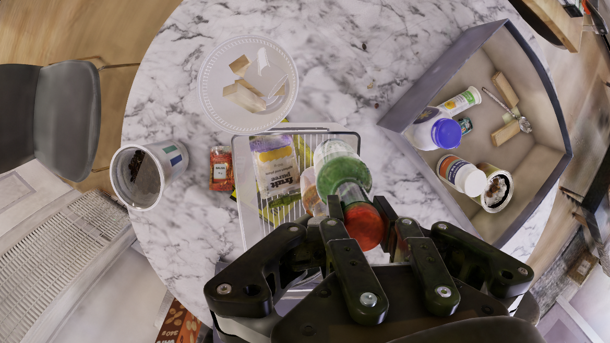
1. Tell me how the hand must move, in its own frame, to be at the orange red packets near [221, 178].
Left by 18.2 cm, down by 5.8 cm, forward by 25.6 cm.
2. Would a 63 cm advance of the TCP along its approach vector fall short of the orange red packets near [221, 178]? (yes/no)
No.
